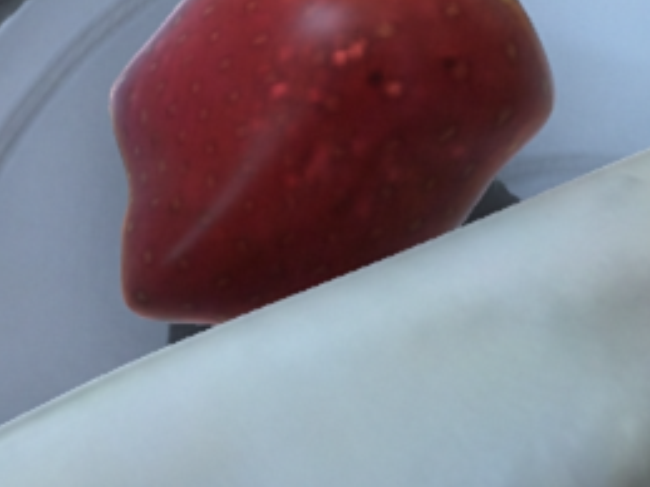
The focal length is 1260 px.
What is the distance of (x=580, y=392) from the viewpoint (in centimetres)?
10.0

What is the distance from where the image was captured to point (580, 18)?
15.9 centimetres

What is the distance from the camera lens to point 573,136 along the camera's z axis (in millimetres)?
148

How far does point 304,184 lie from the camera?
111 mm

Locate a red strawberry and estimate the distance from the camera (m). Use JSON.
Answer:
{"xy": [234, 114], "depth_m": 0.113}

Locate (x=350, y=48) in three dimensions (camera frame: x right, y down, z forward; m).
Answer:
(0.002, -0.017, 0.111)

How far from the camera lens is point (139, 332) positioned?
12.8 centimetres

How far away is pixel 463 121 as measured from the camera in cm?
11.3

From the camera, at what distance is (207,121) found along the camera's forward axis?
0.375 ft

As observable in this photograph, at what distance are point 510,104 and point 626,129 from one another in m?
0.038

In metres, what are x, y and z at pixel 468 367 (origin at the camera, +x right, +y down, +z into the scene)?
(0.011, 0.010, 0.100)

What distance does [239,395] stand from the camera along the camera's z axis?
9.5 cm
